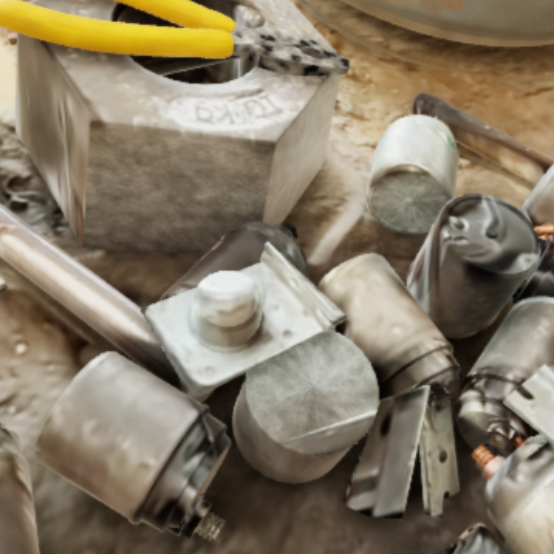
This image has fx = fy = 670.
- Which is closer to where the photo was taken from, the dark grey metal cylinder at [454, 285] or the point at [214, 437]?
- The point at [214, 437].
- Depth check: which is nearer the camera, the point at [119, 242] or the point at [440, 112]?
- The point at [119, 242].
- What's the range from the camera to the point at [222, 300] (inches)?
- 11.5 in.
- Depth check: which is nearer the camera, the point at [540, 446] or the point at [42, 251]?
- The point at [540, 446].
